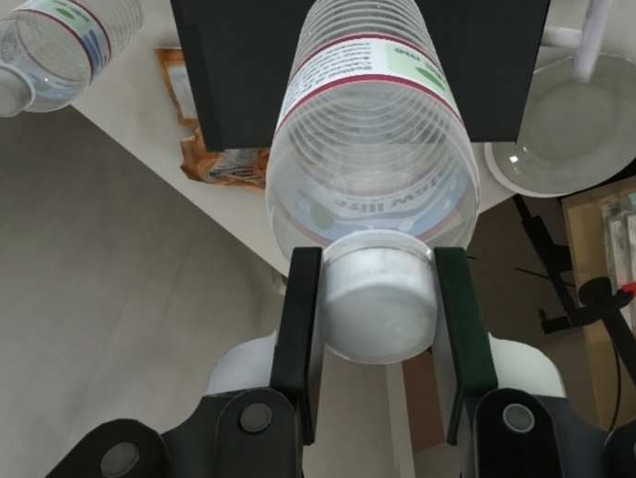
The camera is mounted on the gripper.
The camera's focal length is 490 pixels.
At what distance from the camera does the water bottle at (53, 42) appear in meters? 0.324 meters.
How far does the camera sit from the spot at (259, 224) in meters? 0.624 meters.
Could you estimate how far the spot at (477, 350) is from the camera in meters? 0.085 meters.
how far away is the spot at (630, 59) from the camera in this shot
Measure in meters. 0.461 meters.
